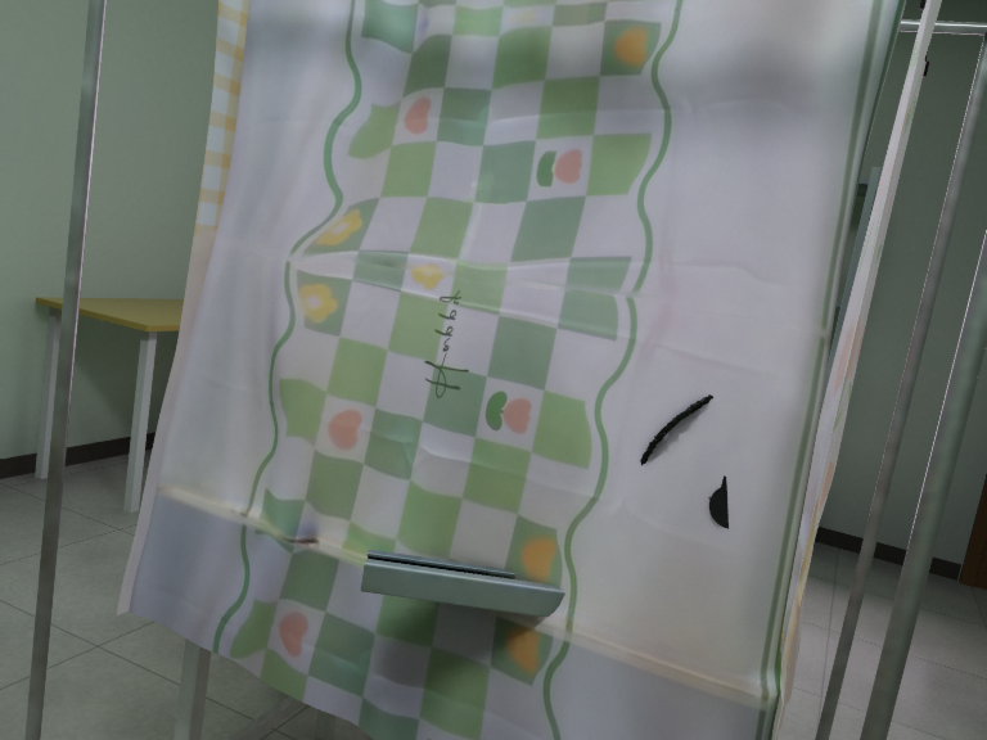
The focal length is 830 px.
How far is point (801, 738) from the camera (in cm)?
236.7
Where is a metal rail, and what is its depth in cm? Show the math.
Location: (447, 589)
Edges: (363, 570), (562, 598)
Apparent span = sqrt((562 - 363)^2 + (598 - 570)^2) = 201 px
Physical span ≈ 27.5 cm
Depth = focal length * physical span / apparent span = 830 * 27.5 / 201 = 113.6 cm
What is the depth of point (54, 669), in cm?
210.1
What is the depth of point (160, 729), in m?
1.939
